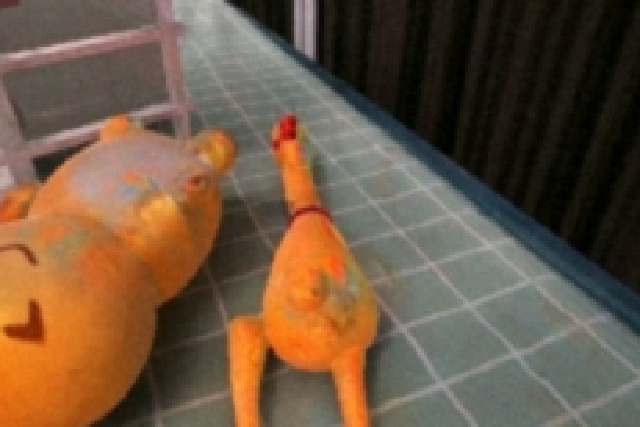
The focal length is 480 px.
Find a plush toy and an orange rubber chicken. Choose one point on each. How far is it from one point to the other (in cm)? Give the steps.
Plush toy: pixel (37, 328), depth: about 18.2 cm
Orange rubber chicken: pixel (297, 314), depth: about 23.5 cm
Difference across the image: about 10.1 cm
Depth difference = 23.5 - 18.2 = 5.3 cm
Straight-line distance = sqrt(difference across the image^2 + depth difference^2) = sqrt(10.1^2 + 5.3^2) = 11.4 cm
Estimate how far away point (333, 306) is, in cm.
23.4
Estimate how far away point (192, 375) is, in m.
0.257
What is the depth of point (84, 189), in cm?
24.2
